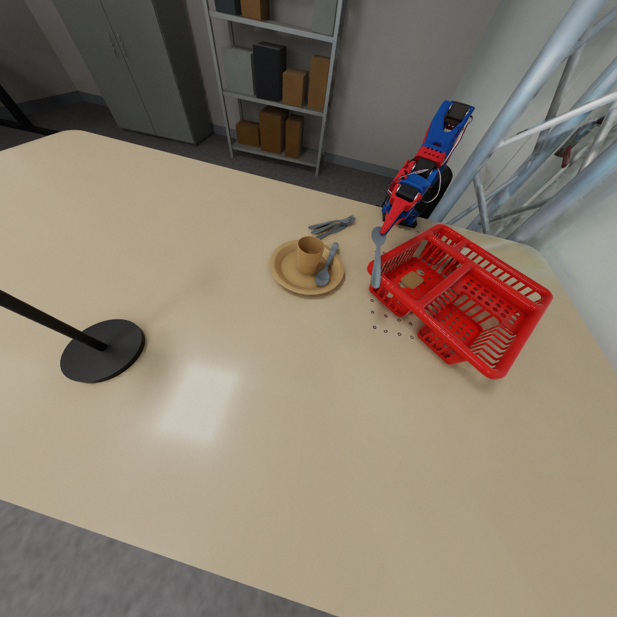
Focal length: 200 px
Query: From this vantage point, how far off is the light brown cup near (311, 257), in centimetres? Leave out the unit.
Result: 38.1
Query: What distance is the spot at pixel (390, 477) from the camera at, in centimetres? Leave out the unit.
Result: 26.2
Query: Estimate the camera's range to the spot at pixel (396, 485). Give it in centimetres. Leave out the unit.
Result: 25.8
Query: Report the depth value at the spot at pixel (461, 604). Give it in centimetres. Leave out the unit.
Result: 21.0
